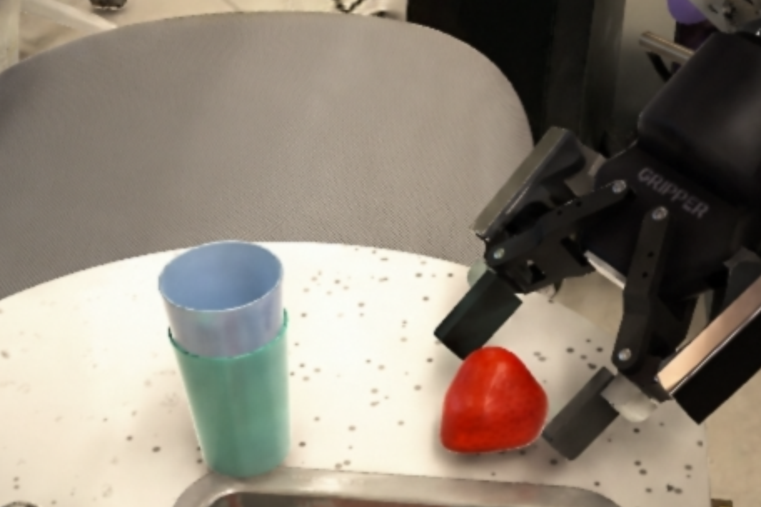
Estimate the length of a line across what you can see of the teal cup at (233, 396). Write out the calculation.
Real size: about 4.1 cm
Endpoints: (188, 404), (290, 388)
Size in the image = sqrt((290 - 188)^2 + (404 - 388)^2) = 103 px
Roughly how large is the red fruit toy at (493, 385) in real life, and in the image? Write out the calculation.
Real size: about 4.3 cm
Endpoints: (493, 346), (493, 451)
Size in the image = 451 - 346 = 105 px
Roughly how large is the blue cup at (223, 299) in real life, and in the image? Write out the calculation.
Real size: about 4.6 cm
Endpoints: (161, 299), (283, 299)
Size in the image = 283 - 161 = 122 px
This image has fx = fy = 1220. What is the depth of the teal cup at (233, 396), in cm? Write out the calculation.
Depth = focal length * real size / size in the image = 1220 * 4.1 / 103 = 48.6 cm
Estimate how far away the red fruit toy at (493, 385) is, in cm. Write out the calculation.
Depth = focal length * real size / size in the image = 1220 * 4.3 / 105 = 50.0 cm
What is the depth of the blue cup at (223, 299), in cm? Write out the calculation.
Depth = focal length * real size / size in the image = 1220 * 4.6 / 122 = 46.0 cm
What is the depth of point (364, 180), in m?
0.843
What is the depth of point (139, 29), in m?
1.051
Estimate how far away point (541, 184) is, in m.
0.522
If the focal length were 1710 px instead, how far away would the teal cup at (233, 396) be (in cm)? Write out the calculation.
Depth = focal length * real size / size in the image = 1710 * 4.1 / 103 = 68.1 cm
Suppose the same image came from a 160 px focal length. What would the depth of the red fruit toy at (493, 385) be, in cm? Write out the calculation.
Depth = focal length * real size / size in the image = 160 * 4.3 / 105 = 6.6 cm
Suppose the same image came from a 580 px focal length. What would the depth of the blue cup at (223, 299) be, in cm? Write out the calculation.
Depth = focal length * real size / size in the image = 580 * 4.6 / 122 = 21.9 cm
